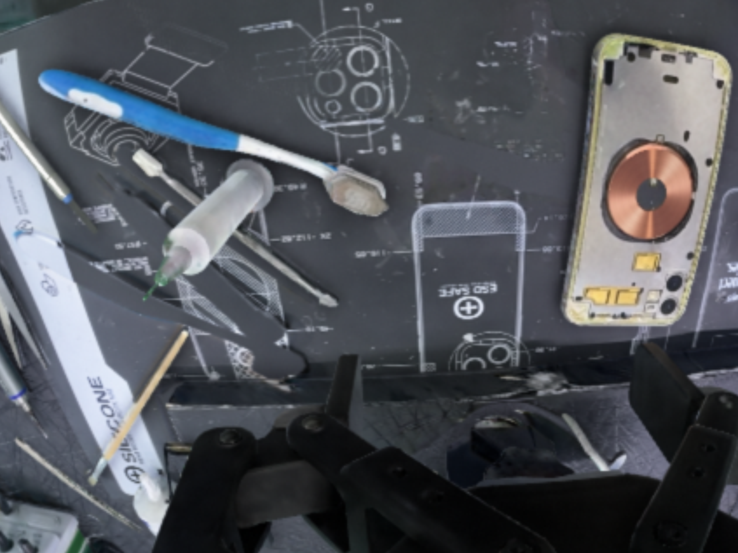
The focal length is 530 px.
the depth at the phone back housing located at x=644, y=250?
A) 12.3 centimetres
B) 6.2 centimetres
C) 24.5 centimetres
C

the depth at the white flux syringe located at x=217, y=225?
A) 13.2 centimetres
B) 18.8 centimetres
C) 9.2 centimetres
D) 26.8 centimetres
B

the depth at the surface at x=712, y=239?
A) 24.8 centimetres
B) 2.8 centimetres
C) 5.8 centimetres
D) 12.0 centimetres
A

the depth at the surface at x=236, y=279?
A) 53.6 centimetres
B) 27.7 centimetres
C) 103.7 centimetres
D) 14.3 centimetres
B

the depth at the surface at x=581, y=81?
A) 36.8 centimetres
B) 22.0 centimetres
B

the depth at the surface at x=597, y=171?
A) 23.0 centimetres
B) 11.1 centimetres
A

